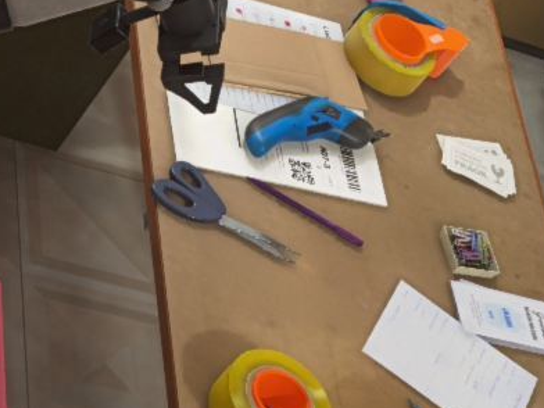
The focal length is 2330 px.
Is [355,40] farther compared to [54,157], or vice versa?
[54,157]

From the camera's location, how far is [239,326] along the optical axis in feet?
8.655

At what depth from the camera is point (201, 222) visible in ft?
8.880

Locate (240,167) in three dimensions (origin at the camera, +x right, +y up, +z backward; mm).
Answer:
(-37, 44, -2799)

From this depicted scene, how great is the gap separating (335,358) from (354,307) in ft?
0.306

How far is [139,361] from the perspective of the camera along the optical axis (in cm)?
382.5

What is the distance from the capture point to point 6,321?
3729 mm

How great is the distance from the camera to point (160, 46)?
246.7 centimetres

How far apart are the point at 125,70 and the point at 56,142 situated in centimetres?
30.0

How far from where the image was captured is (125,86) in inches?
166.18

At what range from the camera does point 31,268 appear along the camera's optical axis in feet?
12.557

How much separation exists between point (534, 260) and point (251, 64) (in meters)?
0.441

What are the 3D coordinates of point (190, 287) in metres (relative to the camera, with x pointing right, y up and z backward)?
(-0.092, -0.095, -2.636)

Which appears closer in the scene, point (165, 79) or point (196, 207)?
point (165, 79)

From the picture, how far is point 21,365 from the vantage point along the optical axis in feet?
12.103

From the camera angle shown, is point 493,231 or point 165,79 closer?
point 165,79

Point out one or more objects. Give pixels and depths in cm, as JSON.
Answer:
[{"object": "white paper sheet", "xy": [412, 336], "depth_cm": 277.1}, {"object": "white printed list sheet", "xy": [297, 24], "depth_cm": 303.2}]

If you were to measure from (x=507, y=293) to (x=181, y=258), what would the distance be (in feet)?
1.544
